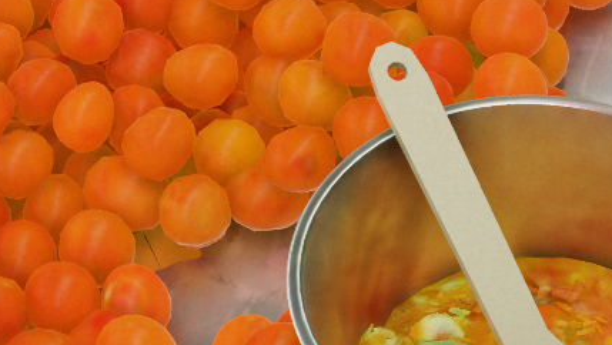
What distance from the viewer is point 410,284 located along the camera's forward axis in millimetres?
606

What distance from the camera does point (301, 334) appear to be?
0.50m

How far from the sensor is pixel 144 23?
68.4cm

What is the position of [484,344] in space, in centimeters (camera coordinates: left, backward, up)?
(-6.3, -57.5, -6.1)

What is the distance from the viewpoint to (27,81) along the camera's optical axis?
0.64 meters

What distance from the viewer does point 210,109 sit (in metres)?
0.68

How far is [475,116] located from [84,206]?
0.17 m

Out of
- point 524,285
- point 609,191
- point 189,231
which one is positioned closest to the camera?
point 524,285

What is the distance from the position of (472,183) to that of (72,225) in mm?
165

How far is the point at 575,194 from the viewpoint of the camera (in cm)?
58.9

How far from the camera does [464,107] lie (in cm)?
56.7

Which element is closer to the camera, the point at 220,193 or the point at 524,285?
the point at 524,285

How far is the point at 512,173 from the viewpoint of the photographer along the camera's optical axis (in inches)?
23.12

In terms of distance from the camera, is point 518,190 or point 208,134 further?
point 208,134

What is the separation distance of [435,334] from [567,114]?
0.09m

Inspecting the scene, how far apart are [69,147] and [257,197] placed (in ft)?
0.26

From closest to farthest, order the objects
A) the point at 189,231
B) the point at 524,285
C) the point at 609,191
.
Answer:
the point at 524,285 < the point at 609,191 < the point at 189,231

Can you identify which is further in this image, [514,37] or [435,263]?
[514,37]

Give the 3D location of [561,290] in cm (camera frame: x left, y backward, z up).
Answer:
(-9.3, -59.1, -4.3)

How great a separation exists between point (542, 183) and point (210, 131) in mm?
137

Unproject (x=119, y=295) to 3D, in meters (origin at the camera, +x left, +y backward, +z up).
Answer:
(0.069, -0.604, -0.046)

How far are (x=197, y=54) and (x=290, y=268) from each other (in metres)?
0.15

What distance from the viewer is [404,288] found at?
0.60m
